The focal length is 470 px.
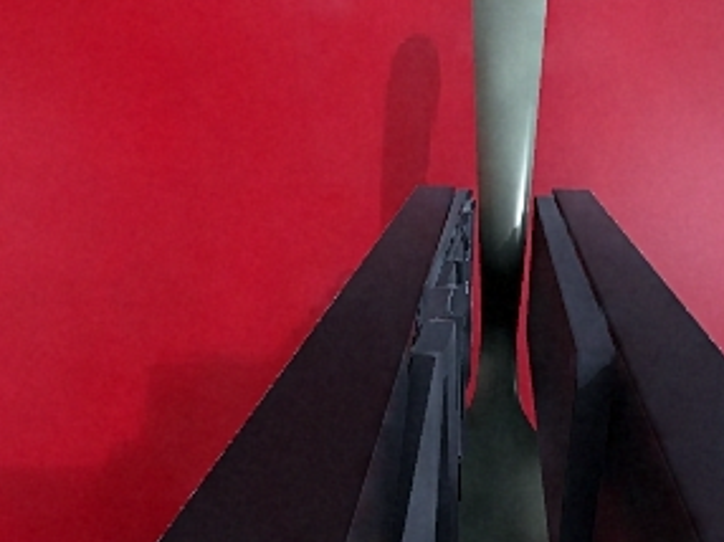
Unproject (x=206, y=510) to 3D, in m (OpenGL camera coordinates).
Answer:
(-0.006, -0.011, -0.026)

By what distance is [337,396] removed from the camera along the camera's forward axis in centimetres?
3.2

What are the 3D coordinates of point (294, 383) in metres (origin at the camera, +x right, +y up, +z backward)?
(-0.003, -0.007, -0.034)

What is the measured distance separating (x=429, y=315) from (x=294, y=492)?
19mm

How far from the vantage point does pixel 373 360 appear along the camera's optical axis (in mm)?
35

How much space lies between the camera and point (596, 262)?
0.045 meters

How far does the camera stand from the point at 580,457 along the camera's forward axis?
3.7 cm

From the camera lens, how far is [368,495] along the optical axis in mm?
27

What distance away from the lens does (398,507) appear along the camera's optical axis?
0.111ft

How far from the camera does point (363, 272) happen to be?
0.160ft

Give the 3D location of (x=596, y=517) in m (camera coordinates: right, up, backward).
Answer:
(0.022, -0.022, -0.039)

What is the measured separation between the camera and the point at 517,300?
7.3 centimetres

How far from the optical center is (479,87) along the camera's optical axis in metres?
0.076
